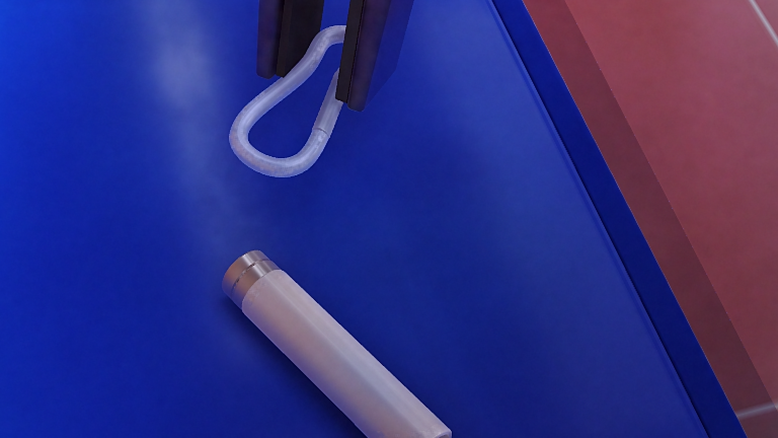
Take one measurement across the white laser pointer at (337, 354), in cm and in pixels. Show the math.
True size ~ 1.3 cm
Opposite edges: (312, 382), (354, 337)
Size in the image = sqrt((354 - 312)**2 + (382 - 337)**2) = 62 px
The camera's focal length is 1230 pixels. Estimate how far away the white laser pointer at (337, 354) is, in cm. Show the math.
Depth = focal length * true size / size in the image = 1230 * 1.3 / 62 = 25.8 cm
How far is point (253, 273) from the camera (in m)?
0.267
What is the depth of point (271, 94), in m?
0.281
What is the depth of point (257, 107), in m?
0.279
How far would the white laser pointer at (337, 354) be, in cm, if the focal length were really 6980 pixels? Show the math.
Depth = focal length * true size / size in the image = 6980 * 1.3 / 62 = 146.4 cm
